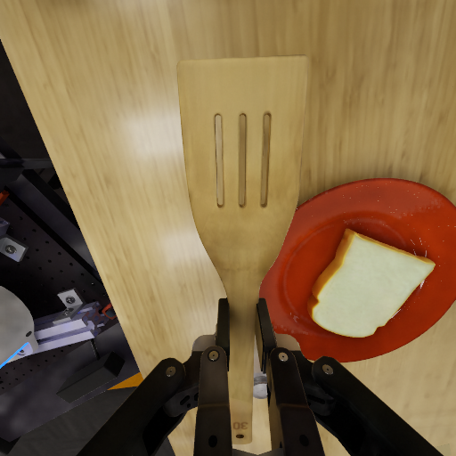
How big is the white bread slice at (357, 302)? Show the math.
Actual size ≈ 13.3 cm
Edge pixels: (340, 334), (391, 245)
Apparent size = √((391 - 340)² + (334 - 245)²) = 103 px
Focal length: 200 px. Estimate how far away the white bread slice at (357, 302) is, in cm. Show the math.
Depth = focal length × actual size / apparent size = 200 × 13.3 / 103 = 25.8 cm
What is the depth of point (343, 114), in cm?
19.7
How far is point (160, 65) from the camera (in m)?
0.184
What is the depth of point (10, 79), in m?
0.871
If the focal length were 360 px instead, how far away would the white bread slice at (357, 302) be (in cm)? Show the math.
Depth = focal length × actual size / apparent size = 360 × 13.3 / 103 = 46.5 cm
